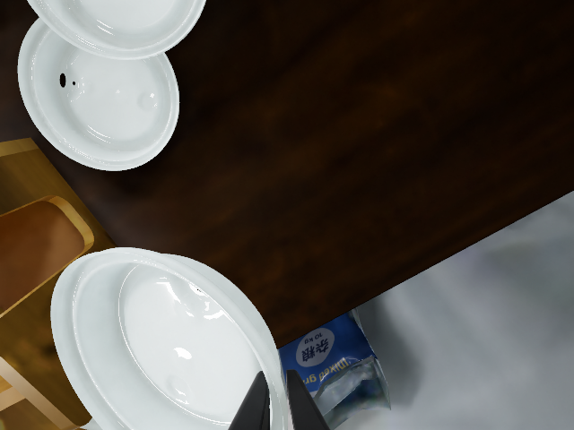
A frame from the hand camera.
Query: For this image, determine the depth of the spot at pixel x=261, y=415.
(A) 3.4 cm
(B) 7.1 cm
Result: B
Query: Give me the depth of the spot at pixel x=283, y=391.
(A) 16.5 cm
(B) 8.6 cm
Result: B
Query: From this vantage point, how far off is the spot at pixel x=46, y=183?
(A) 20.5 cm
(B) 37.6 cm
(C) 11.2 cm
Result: A
